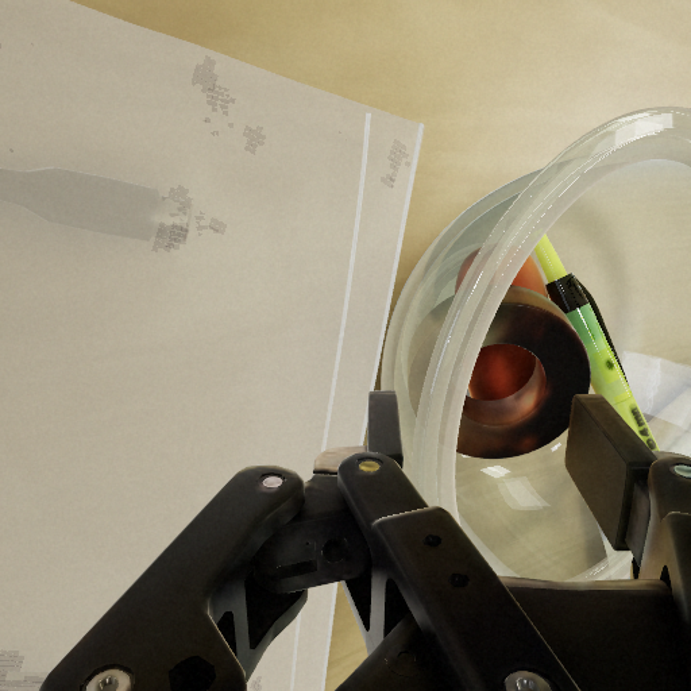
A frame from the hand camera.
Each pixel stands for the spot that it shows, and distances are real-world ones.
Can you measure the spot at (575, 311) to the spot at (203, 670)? 20.6 centimetres
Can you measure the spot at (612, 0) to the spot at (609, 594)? 25.5 centimetres
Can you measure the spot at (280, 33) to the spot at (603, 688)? 18.1 centimetres
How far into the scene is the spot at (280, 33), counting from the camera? 18.8 centimetres
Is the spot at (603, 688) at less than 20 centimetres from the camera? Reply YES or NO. YES
